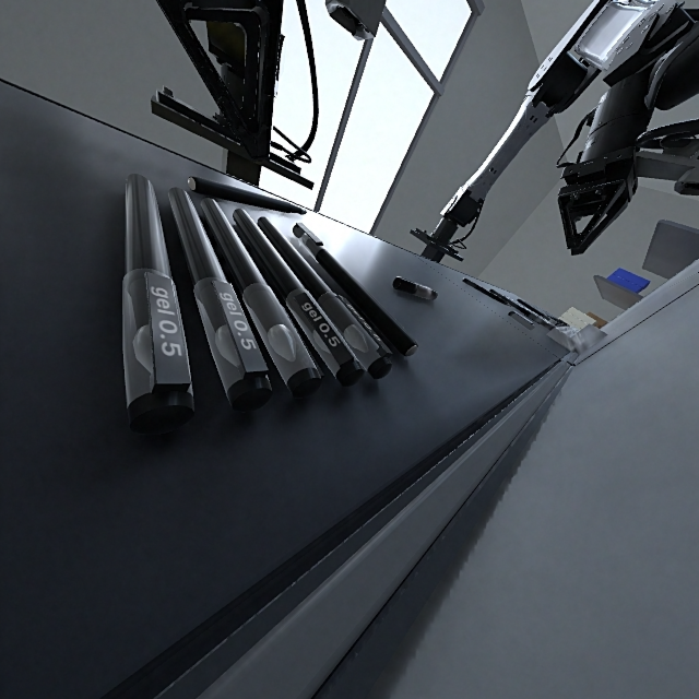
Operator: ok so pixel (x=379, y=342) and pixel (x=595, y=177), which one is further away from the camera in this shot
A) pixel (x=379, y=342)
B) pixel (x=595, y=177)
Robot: B)
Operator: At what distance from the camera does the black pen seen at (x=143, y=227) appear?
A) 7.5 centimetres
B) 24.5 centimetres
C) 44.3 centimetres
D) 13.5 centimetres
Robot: A)
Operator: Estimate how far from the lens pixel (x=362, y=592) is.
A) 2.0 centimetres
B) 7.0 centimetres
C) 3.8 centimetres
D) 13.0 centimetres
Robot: C)
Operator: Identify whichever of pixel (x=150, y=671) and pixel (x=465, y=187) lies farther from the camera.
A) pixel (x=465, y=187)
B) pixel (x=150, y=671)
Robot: A)
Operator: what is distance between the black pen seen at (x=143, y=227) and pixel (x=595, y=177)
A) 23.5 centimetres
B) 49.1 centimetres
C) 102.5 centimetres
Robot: B)
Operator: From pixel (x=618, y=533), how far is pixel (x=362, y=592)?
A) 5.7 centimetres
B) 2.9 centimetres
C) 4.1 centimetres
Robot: C)
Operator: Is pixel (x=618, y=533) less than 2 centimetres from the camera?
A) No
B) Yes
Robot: A)
